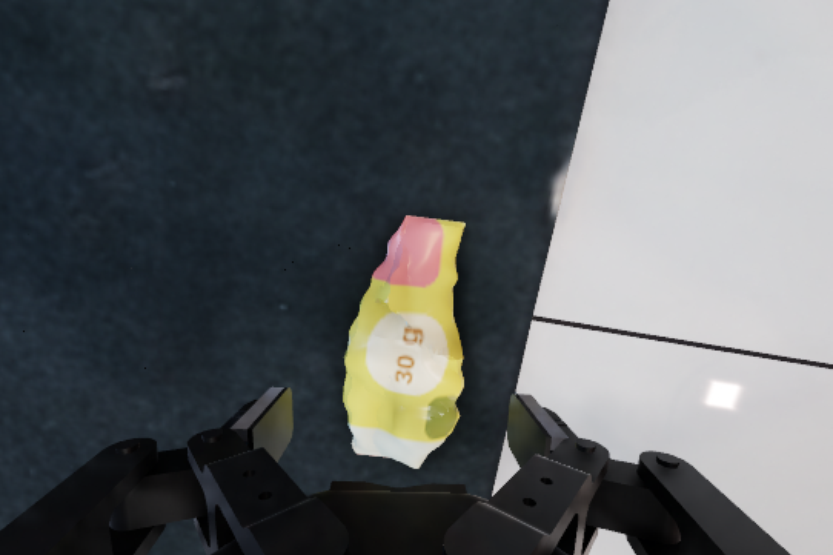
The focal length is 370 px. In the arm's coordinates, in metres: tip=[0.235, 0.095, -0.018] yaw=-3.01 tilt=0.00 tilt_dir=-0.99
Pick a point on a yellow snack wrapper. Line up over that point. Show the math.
Yellow snack wrapper: at (394, 397)
Going straight down, the gripper lands at: (402, 379)
Gap right in the picture: about -0.005 m
Gap up in the picture: about -0.012 m
Picture right, in the arm's axes = (cos(yaw), sin(yaw)) = (cos(-3.01), sin(-3.01)) = (-0.991, -0.131)
Picture up, in the arm's axes = (-sin(yaw), cos(yaw)) = (0.131, -0.991)
Move = gap right * picture right + gap up * picture up = -0.005 * (-0.991, -0.131) + (-0.012) * (0.131, -0.991) = (0.003, 0.013) m
Goal = tip + move = (0.235, 0.095) + (0.003, 0.013) = (0.238, 0.108) m
Length of the move = sqrt(0.003^2 + 0.013^2) = 0.013 m
Lined up to begin with (within 0.02 m)? 0.013 < 0.02, so yes
